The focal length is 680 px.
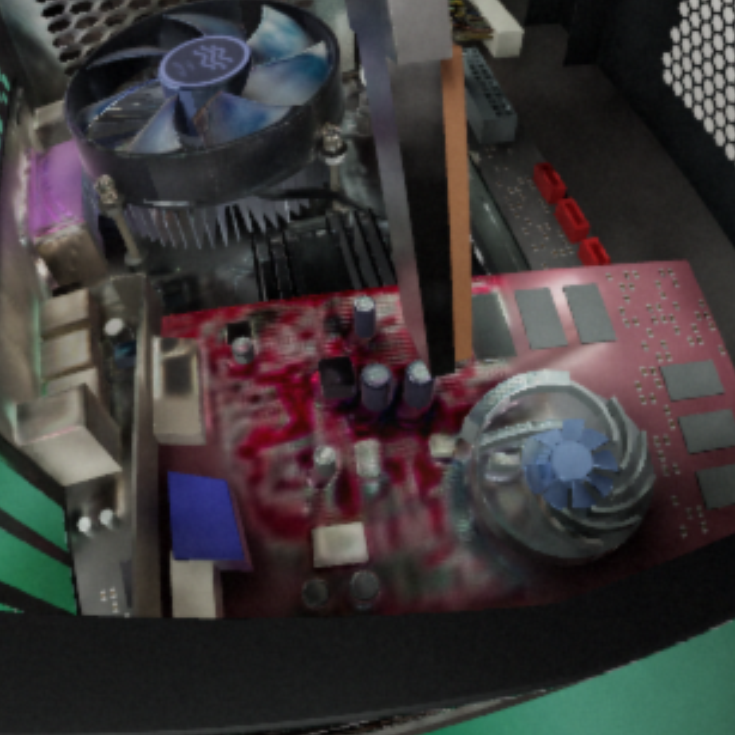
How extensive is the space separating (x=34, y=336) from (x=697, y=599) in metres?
0.213

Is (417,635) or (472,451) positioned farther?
(472,451)

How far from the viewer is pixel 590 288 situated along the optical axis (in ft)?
0.632

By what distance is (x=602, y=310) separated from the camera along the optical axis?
0.189 meters

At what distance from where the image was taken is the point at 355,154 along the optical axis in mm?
263

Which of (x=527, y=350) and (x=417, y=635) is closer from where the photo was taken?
(x=417, y=635)

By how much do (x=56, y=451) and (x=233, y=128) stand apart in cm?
11.0

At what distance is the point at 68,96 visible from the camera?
0.679ft

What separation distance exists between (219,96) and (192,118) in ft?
0.045

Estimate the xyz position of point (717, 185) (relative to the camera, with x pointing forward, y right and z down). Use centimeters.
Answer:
(25.8, 14.7, -7.9)

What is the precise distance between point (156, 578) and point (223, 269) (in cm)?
11.9

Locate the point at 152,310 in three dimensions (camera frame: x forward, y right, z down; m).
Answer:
(0.181, -0.059, -0.016)

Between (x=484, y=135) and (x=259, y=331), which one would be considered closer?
(x=259, y=331)

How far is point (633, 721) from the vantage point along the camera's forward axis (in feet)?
0.584

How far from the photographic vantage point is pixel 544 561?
152mm

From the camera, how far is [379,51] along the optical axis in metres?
0.073

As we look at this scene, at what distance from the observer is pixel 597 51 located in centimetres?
31.4
